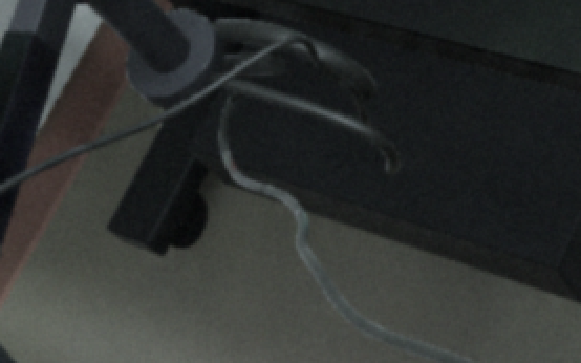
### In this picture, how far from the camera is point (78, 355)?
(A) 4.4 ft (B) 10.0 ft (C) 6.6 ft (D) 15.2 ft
C

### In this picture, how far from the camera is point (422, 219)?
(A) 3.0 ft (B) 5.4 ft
B

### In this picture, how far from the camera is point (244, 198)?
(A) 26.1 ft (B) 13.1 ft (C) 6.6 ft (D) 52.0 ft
C

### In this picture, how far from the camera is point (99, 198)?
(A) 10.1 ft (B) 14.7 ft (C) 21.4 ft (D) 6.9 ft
D

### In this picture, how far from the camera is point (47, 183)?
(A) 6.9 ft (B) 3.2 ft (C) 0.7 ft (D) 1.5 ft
A

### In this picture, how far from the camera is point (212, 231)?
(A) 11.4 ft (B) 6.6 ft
B

